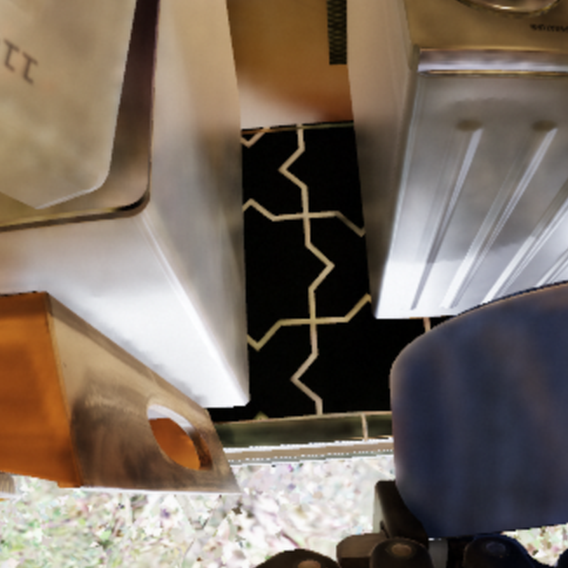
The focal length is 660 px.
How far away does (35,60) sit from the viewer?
0.13m

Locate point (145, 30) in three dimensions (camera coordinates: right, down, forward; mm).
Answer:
(-42, -78, 190)

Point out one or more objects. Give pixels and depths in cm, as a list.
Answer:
- wooden tray [70,422]: 18.4 cm

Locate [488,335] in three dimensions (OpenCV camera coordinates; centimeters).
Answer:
(4.1, 1.0, 12.9)

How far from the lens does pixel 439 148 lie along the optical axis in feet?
0.80

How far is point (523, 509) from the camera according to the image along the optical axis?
0.368 feet

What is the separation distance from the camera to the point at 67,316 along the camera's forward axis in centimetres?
22.5

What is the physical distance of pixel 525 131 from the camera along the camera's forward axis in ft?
0.75

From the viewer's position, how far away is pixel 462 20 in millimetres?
191

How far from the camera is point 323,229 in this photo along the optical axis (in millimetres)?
649

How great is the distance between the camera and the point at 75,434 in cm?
18.3
